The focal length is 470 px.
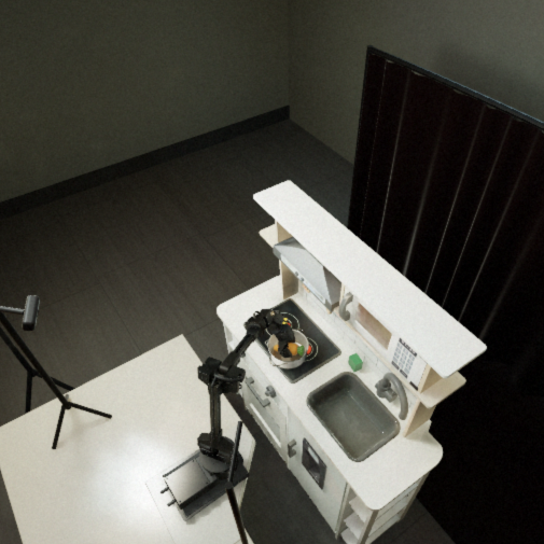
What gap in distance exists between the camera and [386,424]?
4.255 ft

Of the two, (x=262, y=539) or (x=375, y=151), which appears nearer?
(x=262, y=539)

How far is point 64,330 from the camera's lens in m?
2.244

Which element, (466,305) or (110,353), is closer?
(466,305)

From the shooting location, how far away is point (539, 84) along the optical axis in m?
1.882

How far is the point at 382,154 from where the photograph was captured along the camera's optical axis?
2.040 meters

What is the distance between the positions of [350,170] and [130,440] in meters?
2.253

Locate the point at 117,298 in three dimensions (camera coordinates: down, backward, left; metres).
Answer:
(0.137, -2.370, 0.761)

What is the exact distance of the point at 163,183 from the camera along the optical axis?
3.042 metres

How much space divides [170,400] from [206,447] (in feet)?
1.006

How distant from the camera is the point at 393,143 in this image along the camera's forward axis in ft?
6.543

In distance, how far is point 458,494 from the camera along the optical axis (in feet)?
5.359

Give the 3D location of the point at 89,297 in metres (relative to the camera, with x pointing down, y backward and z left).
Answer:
(0.132, -2.382, 0.901)

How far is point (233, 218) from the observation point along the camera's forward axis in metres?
2.784

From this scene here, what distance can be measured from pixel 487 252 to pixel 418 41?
115.3 cm

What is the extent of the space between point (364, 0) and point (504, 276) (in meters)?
1.629

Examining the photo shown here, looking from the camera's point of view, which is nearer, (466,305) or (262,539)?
(262,539)
